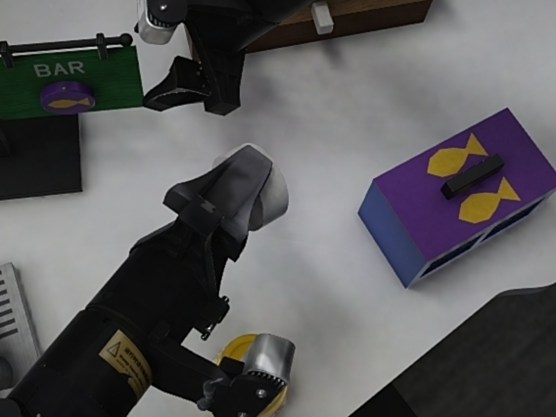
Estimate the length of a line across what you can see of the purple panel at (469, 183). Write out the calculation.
Physical size ≈ 8.4 cm
Edge pixels: (444, 140), (493, 224)
Size in pixels = √((493 − 444)² + (224 − 140)²) = 97 px
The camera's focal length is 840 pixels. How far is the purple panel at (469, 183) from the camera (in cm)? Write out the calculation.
Distance = focal length × physical size ÷ size in pixels = 840 × 8.4 ÷ 97 = 72.7 cm
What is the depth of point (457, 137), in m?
0.75
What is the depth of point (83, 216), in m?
0.79
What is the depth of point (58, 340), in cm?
45.6
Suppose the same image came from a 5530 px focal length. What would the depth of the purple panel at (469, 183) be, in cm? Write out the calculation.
Distance = focal length × physical size ÷ size in pixels = 5530 × 8.4 ÷ 97 = 478.9 cm
